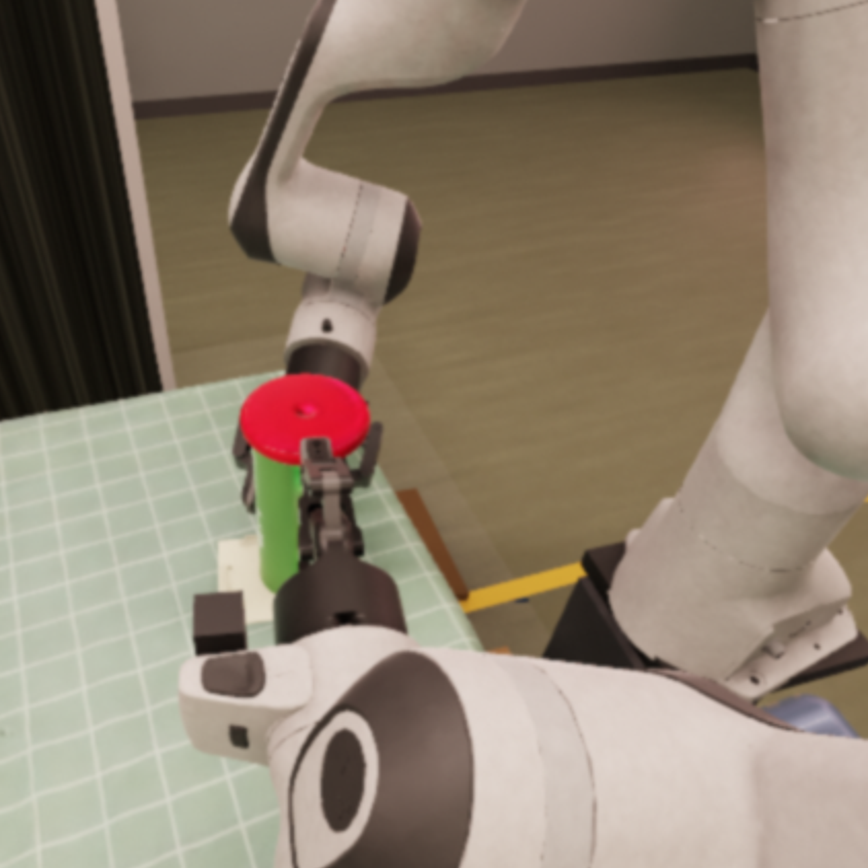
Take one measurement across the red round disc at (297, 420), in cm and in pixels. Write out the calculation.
True span ≈ 9.5 cm
Edges: (241, 420), (369, 420)
Span in the image = 369 − 241 = 128 px
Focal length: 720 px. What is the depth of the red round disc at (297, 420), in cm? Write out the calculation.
Distance = focal length × true span ÷ span in the image = 720 × 9.5 ÷ 128 = 53.4 cm
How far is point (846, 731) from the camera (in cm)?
98.5
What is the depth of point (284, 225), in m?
0.65
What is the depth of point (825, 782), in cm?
22.1
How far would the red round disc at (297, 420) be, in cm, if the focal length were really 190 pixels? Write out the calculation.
Distance = focal length × true span ÷ span in the image = 190 × 9.5 ÷ 128 = 14.1 cm
